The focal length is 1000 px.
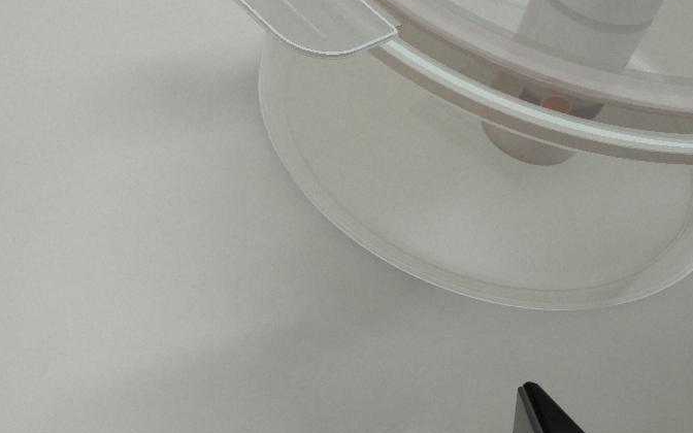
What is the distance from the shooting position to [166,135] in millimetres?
279

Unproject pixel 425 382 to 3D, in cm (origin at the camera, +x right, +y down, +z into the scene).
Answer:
(1.9, 4.0, 24.6)

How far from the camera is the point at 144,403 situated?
0.738 ft

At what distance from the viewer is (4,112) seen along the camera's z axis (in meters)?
0.272

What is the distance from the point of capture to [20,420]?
0.215 m

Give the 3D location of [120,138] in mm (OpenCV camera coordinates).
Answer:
(-64, -22, 275)

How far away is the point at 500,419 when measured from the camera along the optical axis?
9.60 inches

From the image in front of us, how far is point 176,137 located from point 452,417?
0.108 m

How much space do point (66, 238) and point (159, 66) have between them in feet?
0.236

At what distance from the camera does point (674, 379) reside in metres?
0.263

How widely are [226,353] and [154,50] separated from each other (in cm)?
10.9

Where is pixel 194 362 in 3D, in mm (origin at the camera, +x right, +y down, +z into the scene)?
(-36, 34, 235)

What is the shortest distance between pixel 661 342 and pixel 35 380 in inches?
6.25

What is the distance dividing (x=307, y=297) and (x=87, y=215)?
61mm

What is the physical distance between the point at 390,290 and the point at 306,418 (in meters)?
0.045

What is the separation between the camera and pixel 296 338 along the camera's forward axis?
24.5 cm

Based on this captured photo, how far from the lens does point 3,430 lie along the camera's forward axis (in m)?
0.213

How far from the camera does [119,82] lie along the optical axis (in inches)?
11.37
